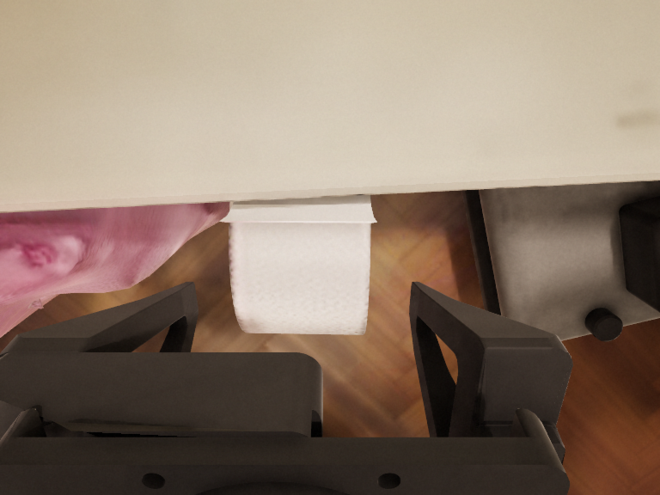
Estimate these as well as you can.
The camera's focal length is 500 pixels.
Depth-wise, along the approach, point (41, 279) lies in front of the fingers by 1.7 cm.
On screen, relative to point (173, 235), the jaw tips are lower.
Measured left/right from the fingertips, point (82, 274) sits 11.4 cm left.
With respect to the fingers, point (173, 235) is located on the left.
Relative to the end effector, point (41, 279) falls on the left.
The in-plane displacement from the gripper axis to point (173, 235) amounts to 11.2 cm left and 6.8 cm down.
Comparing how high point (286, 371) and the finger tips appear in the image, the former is lower.
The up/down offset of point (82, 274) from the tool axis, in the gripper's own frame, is 2.5 cm down.
